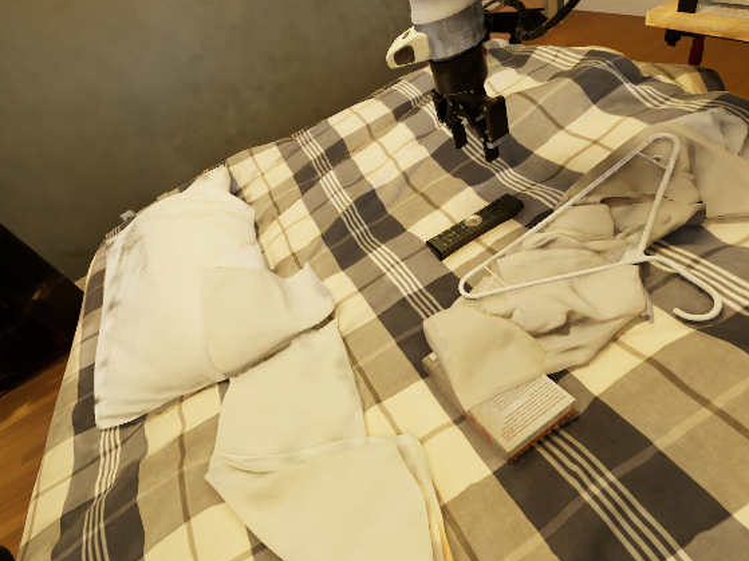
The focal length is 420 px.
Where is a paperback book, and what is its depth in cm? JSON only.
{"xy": [539, 409], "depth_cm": 50.8}
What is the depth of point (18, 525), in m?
1.528
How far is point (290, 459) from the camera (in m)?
0.577
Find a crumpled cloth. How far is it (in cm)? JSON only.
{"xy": [466, 350], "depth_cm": 58.4}
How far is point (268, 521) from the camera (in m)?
0.527
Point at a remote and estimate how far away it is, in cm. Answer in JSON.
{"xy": [508, 210], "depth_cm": 76.9}
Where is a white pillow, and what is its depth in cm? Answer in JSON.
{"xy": [158, 356], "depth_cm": 74.1}
